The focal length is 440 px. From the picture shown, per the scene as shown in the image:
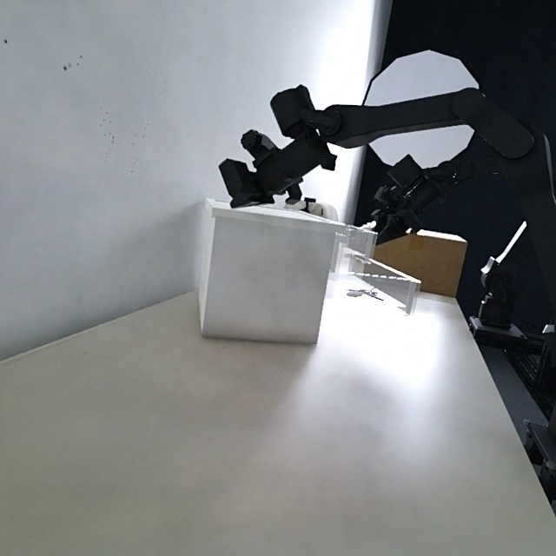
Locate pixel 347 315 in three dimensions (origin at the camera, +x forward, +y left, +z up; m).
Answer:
(1.109, -0.173, -0.094)

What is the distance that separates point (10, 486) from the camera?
384 millimetres

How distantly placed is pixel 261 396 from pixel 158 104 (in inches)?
22.90

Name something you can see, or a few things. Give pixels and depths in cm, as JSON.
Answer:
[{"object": "white drawer cabinet", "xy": [254, 288], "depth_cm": 81.3}]

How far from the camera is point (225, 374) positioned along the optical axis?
66.8 centimetres

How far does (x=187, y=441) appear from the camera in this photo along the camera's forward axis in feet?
1.592

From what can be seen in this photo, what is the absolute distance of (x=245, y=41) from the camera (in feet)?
3.776

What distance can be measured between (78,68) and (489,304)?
0.984m

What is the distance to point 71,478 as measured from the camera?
40.4 centimetres

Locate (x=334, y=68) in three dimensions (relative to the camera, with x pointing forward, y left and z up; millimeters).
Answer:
(2156, -276, 1019)

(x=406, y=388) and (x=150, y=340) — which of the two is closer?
(x=406, y=388)

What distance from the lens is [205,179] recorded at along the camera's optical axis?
1.086 m

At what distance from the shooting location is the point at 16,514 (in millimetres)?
355

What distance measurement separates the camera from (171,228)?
97.7cm

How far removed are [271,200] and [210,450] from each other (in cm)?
46.5

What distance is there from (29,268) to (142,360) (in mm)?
206

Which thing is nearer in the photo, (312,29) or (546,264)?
(546,264)

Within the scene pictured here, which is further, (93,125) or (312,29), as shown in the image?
(312,29)
